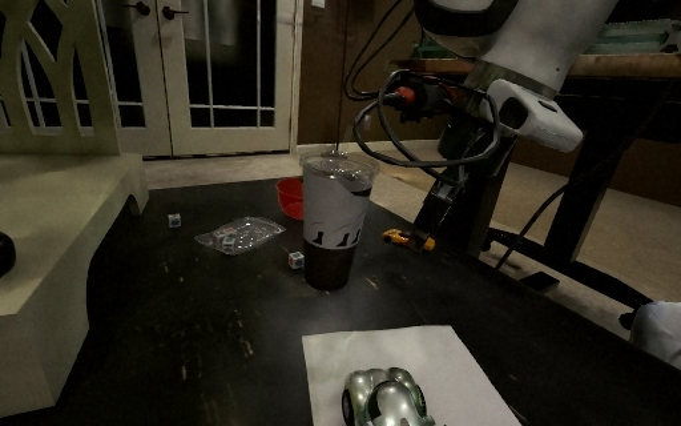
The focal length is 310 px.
the clear small bag @ x=238, y=238 distance to camera: 17.1 inches
range to the cup @ x=329, y=265: 14.2 inches
camera-to-surface at x=503, y=68 distance: 11.4 inches
distance between the cup @ x=329, y=265 and the clear small bag @ x=238, y=238: 6.0 inches
the surface at x=466, y=56 ↔ the surface at x=295, y=254 distance: 13.5 inches
nearest pick (the surface at x=76, y=386, the surface at x=412, y=297): the surface at x=76, y=386
the surface at x=295, y=254 z-depth: 16.4 inches
